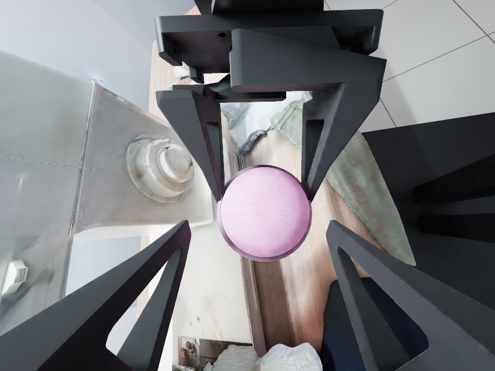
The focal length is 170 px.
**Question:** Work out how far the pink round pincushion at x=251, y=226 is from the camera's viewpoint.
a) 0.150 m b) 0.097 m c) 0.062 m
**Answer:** b

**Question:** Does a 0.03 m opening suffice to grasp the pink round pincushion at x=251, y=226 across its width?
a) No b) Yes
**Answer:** a

